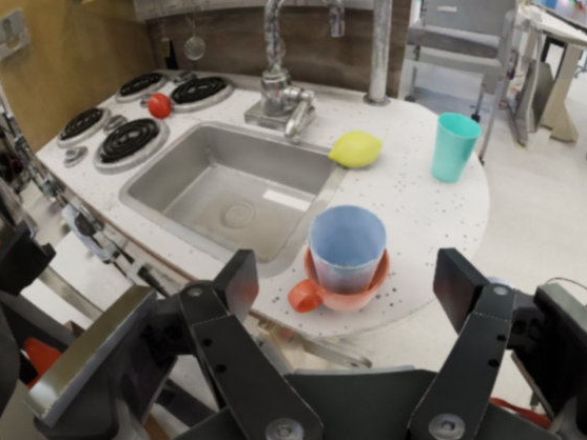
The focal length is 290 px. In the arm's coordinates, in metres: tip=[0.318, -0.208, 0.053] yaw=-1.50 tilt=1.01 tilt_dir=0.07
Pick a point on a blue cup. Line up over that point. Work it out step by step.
Blue cup: at (350, 252)
Where the gripper would land: (340, 327)
Offset right in the image ≈ 0.007 m
Offset up in the image ≈ 0.055 m
Image right, in the arm's axes = (cos(yaw), sin(yaw)) = (cos(-1.50), sin(-1.50)) = (0.071, -0.997)
Image up, in the arm's axes = (-sin(yaw), cos(yaw)) = (0.997, 0.071)
Move = offset right × image right + offset up × image up = 0.007 × (0.071, -0.997) + 0.055 × (0.997, 0.071) = (0.055, -0.003) m
Goal = tip + move = (0.318, -0.208) + (0.055, -0.003) = (0.373, -0.211) m
Distance to move = √(0.055² + (-0.003)²) = 0.055 m
Lined up to begin with (within 0.02 m)? 0.055 ≥ 0.02, so no
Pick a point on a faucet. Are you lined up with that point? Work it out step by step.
Faucet: at (269, 24)
Where the gripper would land: (340, 327)
Offset right in the image ≈ -0.084 m
Offset up in the image ≈ 0.281 m
Image right, in the arm's axes = (cos(yaw), sin(yaw)) = (cos(-1.50), sin(-1.50)) = (0.071, -0.997)
Image up, in the arm's axes = (-sin(yaw), cos(yaw)) = (0.997, 0.071)
Move = offset right × image right + offset up × image up = -0.084 × (0.071, -0.997) + 0.281 × (0.997, 0.071) = (0.274, 0.104) m
Goal = tip + move = (0.318, -0.208) + (0.274, 0.104) = (0.592, -0.104) m
Distance to move = √(0.274² + 0.104²) = 0.293 m
Lined up (within 0.02 m)? 0.293 ≥ 0.02, so no
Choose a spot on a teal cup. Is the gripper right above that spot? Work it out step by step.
Teal cup: at (448, 155)
Where the gripper would land: (340, 327)
Offset right in the image ≈ 0.111 m
Offset up in the image ≈ 0.156 m
Image right, in the arm's axes = (cos(yaw), sin(yaw)) = (cos(-1.50), sin(-1.50)) = (0.071, -0.997)
Image up, in the arm's axes = (-sin(yaw), cos(yaw)) = (0.997, 0.071)
Move = offset right × image right + offset up × image up = 0.111 × (0.071, -0.997) + 0.156 × (0.997, 0.071) = (0.163, -0.100) m
Goal = tip + move = (0.318, -0.208) + (0.163, -0.100) = (0.481, -0.308) m
Distance to move = √(0.163² + (-0.100)²) = 0.191 m
Lined up (within 0.02 m)? 0.191 ≥ 0.02, so no
